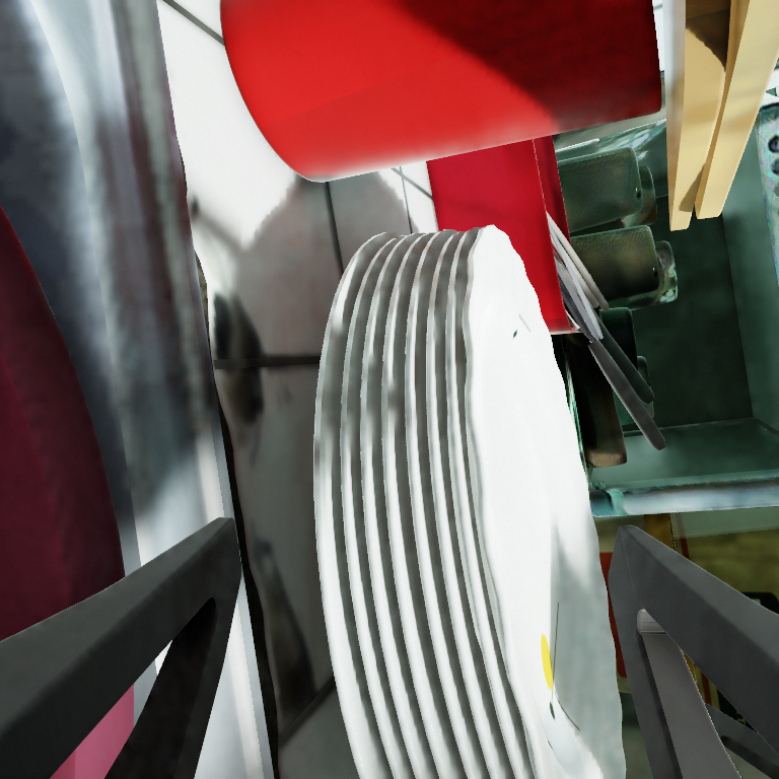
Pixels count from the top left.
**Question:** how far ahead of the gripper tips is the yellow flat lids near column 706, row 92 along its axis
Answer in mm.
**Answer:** The yellow flat lids near column 706, row 92: 45 millimetres.

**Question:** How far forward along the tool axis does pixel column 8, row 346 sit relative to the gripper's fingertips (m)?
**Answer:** Looks like 0.009 metres.

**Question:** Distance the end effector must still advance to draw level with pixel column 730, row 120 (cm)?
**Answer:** Roughly 5.9 centimetres.

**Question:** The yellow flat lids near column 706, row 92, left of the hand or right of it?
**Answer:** Right!

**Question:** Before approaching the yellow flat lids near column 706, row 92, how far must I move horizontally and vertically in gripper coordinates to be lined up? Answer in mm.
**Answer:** The gripper should go 53 millimetres right and 76 millimetres up.

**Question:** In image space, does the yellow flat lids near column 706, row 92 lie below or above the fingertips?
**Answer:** In the photo, the yellow flat lids near column 706, row 92 is above the fingertips.

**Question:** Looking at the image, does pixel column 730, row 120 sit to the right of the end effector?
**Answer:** yes

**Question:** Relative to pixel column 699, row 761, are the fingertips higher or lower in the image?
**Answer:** The fingertips are higher in the image.

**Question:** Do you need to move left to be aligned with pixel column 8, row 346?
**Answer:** yes

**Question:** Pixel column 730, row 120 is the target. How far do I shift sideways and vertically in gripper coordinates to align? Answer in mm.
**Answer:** The alignment correction needed for pixel column 730, row 120 in the end effector's frame is 65 millimetres right and 70 millimetres up.

